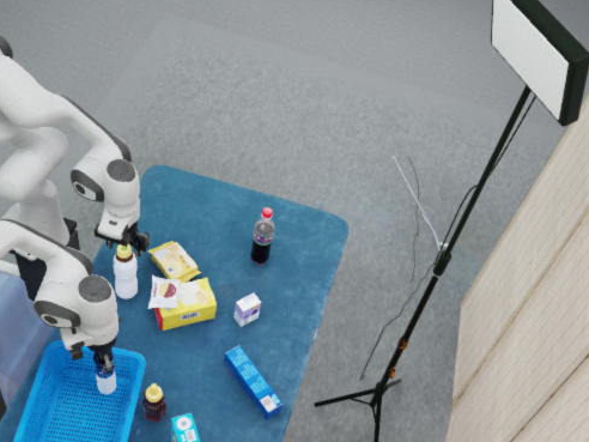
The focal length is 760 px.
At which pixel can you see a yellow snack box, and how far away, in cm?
[196, 306], 218.0 cm

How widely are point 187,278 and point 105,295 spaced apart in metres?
0.659

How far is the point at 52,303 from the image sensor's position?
5.412ft

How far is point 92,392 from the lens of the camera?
6.733ft

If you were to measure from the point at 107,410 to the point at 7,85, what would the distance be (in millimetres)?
881

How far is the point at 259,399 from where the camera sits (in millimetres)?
2057

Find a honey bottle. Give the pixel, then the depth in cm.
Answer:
[156,415], 199.0 cm

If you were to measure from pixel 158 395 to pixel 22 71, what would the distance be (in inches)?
34.20

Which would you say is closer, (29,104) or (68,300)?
(68,300)

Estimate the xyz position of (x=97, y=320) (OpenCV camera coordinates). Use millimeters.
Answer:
(-435, 219, 1672)

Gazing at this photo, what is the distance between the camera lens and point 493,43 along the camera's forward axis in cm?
166.4

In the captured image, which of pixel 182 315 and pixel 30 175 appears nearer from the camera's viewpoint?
pixel 30 175

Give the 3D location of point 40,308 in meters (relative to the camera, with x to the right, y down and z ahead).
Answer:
(-0.558, 0.191, 1.656)

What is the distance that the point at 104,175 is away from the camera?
6.052ft

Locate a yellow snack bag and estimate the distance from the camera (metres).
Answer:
(174, 253), 2.335 metres

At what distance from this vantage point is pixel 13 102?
70.03 inches

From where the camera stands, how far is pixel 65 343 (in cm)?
172.6

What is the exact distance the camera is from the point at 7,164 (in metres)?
1.995

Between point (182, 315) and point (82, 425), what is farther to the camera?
point (182, 315)

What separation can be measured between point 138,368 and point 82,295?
0.455m

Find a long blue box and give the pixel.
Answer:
(263, 395)
